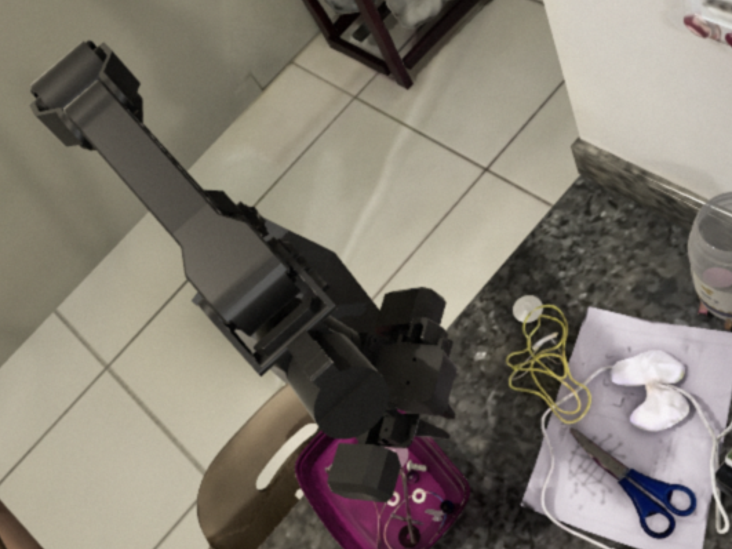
Operator: how far away is the blue handled scissors seen at column 638, row 497 from the camera in this shot
A) 786 millimeters B) 246 millimeters C) 138 millimeters D) 440 millimeters
Robot: A) 786 millimeters
Operator: What is the depth value of the paper sheet seen at column 604, row 424?
A) 836 millimeters B) 1567 millimeters
Robot: A) 836 millimeters
Operator: Is it more than 1000 millimeters from the camera to the spot at column 327, row 526?
A) No B) Yes
Robot: A) No
Operator: How far would I have to move to get from the purple tray seen at column 356, row 527 to the blue handled scissors seen at column 638, row 497 in a straight line?
A) 488 millimeters B) 275 millimeters
Robot: B) 275 millimeters
Operator: I'm wondering how far the paper sheet seen at column 604, row 424 is from the spot at column 246, row 265.
A) 401 millimeters B) 183 millimeters
Robot: A) 401 millimeters
